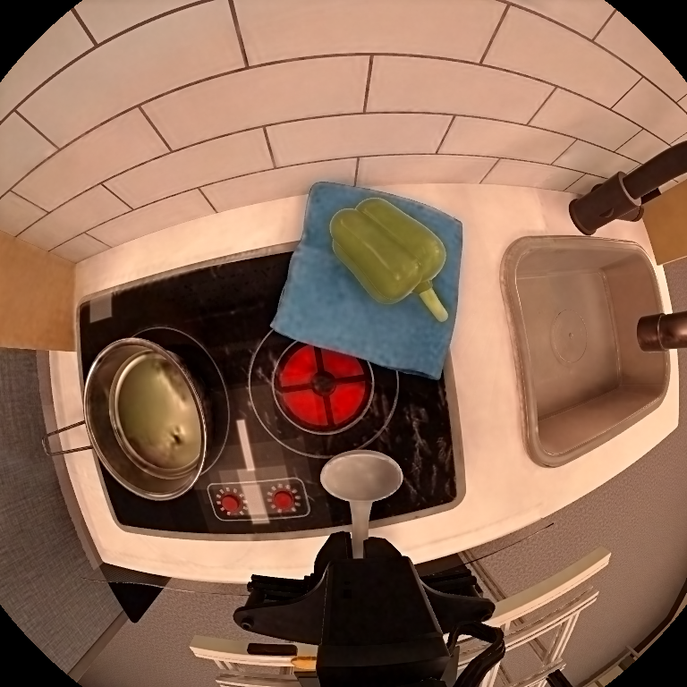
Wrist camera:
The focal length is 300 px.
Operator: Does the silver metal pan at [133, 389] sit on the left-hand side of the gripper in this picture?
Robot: yes
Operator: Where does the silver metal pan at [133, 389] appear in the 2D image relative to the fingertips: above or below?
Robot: The silver metal pan at [133, 389] appears above the fingertips in the 2D image.
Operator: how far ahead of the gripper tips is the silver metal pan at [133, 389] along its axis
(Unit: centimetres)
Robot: Counting only the direction the gripper points, the silver metal pan at [133, 389] is ahead of the jaw tips by 1.9 cm.
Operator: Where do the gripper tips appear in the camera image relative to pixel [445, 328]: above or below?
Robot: In the camera image, the gripper tips are below pixel [445, 328].
